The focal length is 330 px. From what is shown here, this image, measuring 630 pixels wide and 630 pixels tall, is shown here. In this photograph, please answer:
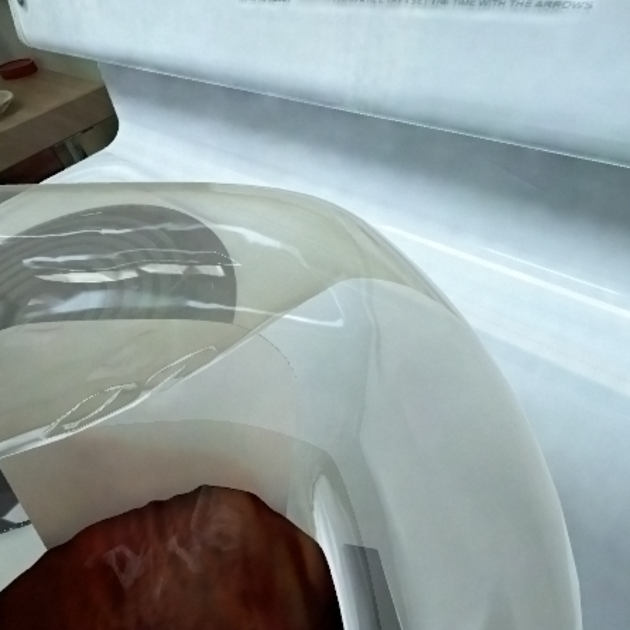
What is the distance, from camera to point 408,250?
233 millimetres

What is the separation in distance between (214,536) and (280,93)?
0.571 feet

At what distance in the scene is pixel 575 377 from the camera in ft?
0.631

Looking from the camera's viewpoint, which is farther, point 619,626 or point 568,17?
point 619,626

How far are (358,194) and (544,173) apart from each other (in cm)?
10.8

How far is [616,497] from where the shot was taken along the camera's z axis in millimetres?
166

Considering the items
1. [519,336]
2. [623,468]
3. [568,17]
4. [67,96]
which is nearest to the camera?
[568,17]

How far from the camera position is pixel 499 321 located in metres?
0.206

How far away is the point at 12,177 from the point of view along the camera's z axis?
0.448 meters

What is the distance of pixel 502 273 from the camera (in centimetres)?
21.6

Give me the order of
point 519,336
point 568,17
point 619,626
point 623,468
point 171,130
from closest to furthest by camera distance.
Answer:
point 568,17 → point 619,626 → point 623,468 → point 519,336 → point 171,130

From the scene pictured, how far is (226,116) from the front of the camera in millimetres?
249

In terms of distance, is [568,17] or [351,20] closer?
[568,17]

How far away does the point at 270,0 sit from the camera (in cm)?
12.8

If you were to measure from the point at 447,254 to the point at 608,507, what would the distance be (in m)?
0.139

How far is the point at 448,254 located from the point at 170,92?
0.899ft

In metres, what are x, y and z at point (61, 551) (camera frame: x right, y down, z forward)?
(-0.055, 0.049, 0.071)

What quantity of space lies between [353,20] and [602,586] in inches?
9.21

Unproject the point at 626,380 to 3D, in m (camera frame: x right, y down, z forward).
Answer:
(0.150, 0.027, 0.188)

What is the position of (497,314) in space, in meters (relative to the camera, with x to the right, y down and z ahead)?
(0.104, -0.005, 0.209)

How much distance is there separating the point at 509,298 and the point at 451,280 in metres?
0.033

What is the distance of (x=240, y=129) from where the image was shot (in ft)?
0.822

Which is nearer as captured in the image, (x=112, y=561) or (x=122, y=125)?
(x=112, y=561)
